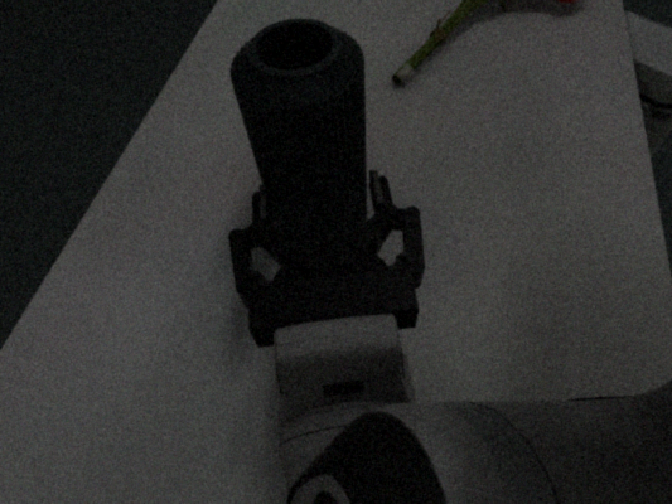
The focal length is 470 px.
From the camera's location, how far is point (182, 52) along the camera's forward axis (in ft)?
6.34

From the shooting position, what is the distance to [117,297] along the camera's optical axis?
45.1cm

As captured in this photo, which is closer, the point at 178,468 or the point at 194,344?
the point at 178,468

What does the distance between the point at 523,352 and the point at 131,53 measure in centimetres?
206.9

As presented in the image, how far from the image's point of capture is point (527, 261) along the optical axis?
44.3cm

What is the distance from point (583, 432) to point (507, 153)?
38.6cm

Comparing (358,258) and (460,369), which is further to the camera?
(460,369)

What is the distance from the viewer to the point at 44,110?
1.79 metres

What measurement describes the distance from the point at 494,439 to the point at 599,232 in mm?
355

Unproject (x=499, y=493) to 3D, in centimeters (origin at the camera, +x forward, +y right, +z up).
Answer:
(15.5, 5.4, -8.0)

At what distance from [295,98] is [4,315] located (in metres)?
1.39

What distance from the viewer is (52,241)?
1447mm

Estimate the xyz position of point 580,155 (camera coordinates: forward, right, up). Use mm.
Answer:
(509, 266, 105)

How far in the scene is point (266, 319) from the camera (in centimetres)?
24.8

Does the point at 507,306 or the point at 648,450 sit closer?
the point at 648,450

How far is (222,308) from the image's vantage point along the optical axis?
1.437 feet

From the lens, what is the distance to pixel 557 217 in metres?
0.47

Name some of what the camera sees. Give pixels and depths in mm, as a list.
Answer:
- red flowers (439, 33): 596 mm
